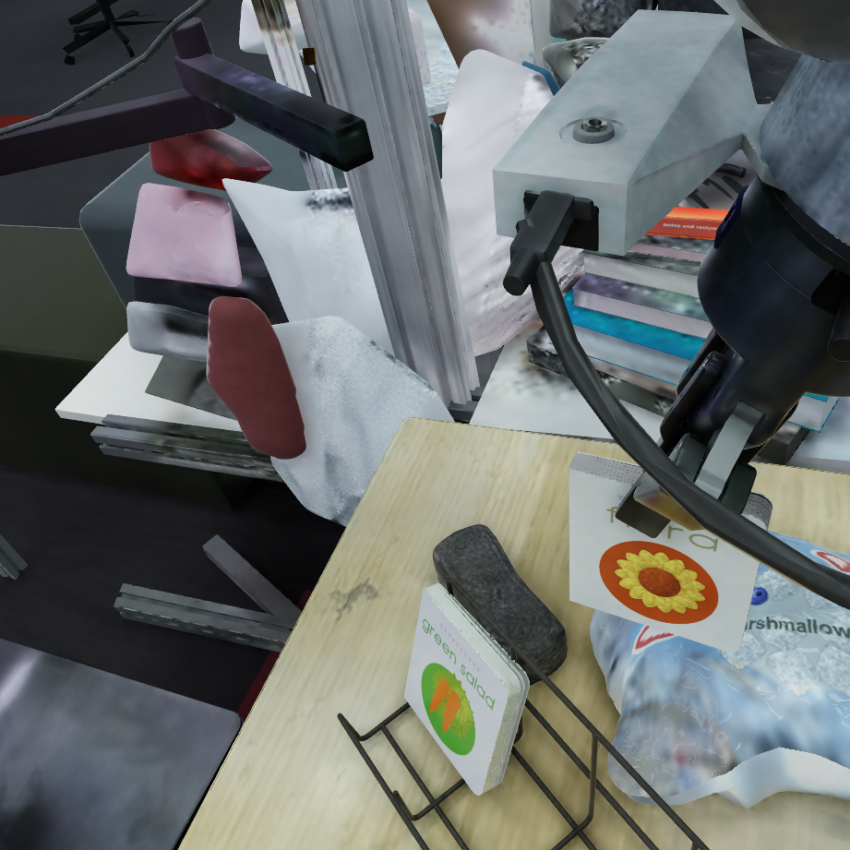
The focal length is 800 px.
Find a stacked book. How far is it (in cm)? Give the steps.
Pixel: (688, 311)
Opposite edges: (639, 322), (647, 287)
Size in pixels = √((647 − 639)² + (322 − 287)²) = 36 px
Actual size ≈ 3.6 cm
Distance = focal length × actual size / size in pixels = 800 × 3.6 / 36 = 80.0 cm
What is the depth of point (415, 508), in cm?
68.9
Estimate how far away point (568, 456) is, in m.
0.70
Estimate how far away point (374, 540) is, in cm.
67.2
